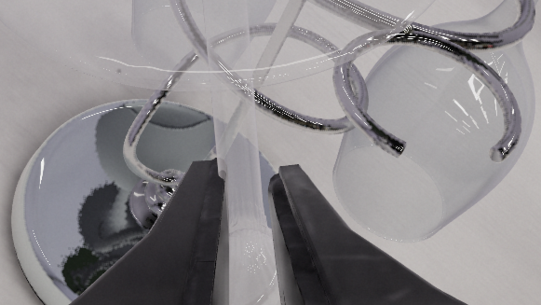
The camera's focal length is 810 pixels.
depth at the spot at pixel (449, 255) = 49 centimetres
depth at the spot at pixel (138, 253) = 10 centimetres
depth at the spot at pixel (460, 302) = 8 centimetres
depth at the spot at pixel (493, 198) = 53 centimetres
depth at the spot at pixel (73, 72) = 48 centimetres
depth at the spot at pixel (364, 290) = 9 centimetres
